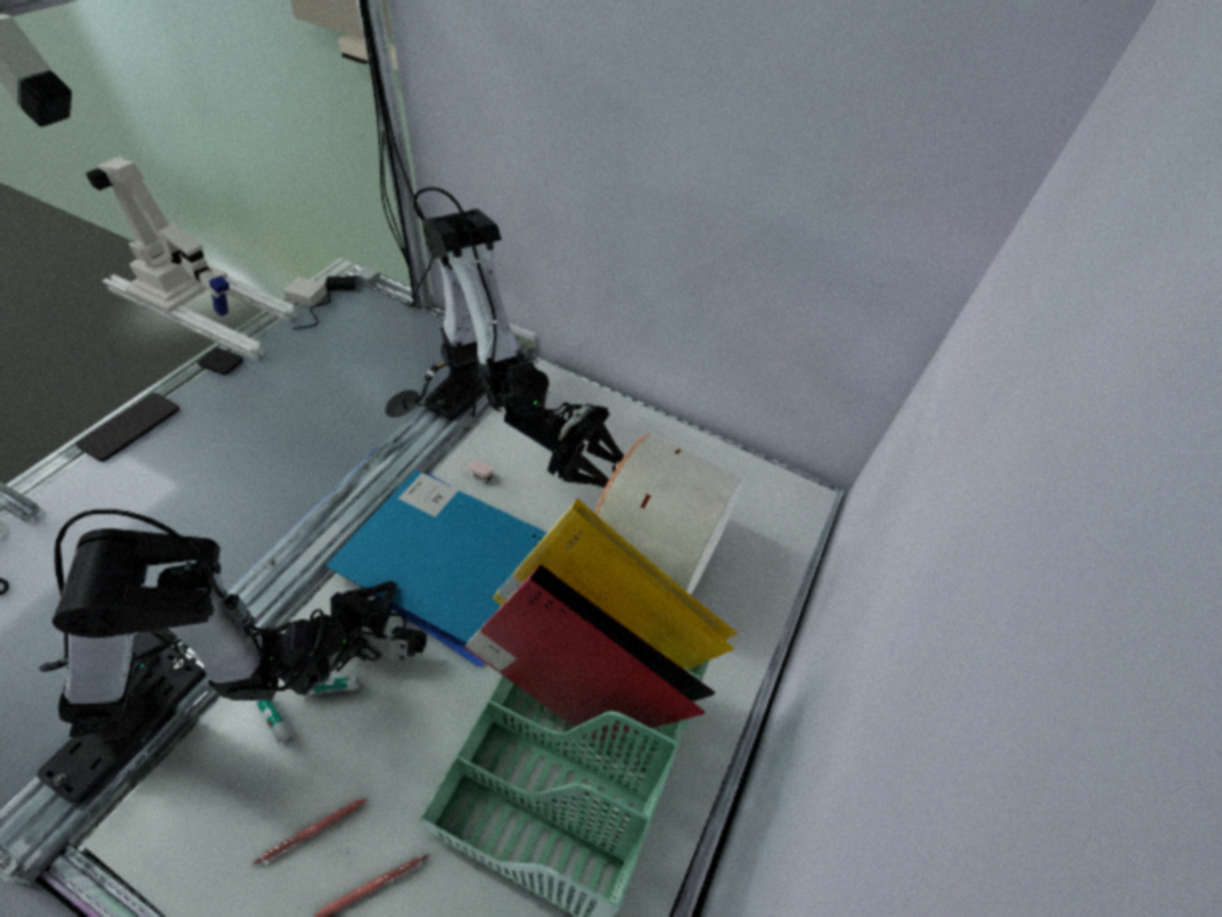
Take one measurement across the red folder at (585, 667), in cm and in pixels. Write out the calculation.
True size ≈ 23.4 cm
Edge pixels: (501, 605), (664, 724)
Size in the image = √((664 − 501)² + (724 − 605)²) = 202 px
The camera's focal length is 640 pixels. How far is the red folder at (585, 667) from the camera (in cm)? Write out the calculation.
Distance = focal length × true size / size in the image = 640 × 23.4 / 202 = 74.1 cm
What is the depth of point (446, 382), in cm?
134.9
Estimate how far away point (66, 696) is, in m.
0.75
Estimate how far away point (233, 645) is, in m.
0.76
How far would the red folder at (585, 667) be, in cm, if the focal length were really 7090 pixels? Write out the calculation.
Distance = focal length × true size / size in the image = 7090 × 23.4 / 202 = 821.3 cm
